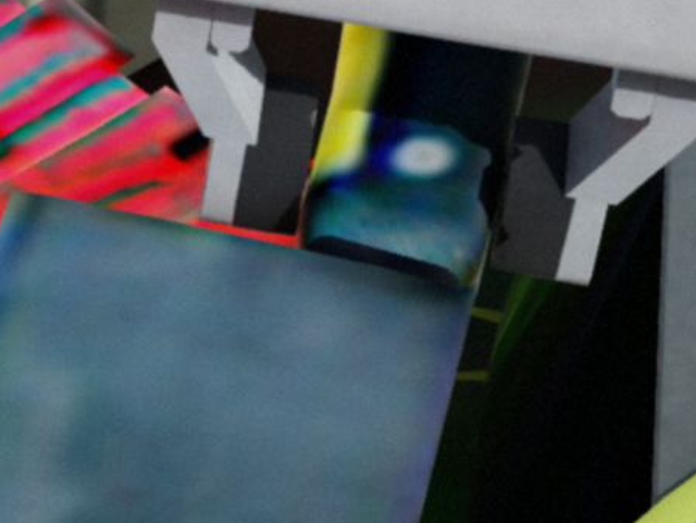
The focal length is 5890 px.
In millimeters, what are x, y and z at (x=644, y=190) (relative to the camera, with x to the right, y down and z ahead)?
(64, -15, 1262)

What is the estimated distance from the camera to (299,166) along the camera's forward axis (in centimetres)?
84.7

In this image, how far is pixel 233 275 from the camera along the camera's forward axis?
0.841m

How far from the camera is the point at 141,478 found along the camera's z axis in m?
0.810

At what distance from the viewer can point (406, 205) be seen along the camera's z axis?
0.848 m

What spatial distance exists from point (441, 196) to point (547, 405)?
44.6cm

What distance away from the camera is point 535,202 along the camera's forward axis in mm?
848

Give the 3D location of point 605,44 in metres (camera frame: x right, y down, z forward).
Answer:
(0.036, -0.030, 0.818)

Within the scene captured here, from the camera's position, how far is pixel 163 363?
0.826m

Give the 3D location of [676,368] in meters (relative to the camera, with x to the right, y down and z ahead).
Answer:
(0.055, 0.018, 0.985)

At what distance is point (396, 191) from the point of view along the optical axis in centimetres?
85.0

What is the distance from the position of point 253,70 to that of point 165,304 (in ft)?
0.132

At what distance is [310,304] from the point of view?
840mm

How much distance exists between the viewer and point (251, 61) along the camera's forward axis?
85.3cm

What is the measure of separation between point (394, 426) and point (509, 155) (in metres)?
0.054

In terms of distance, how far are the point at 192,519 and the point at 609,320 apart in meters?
0.456
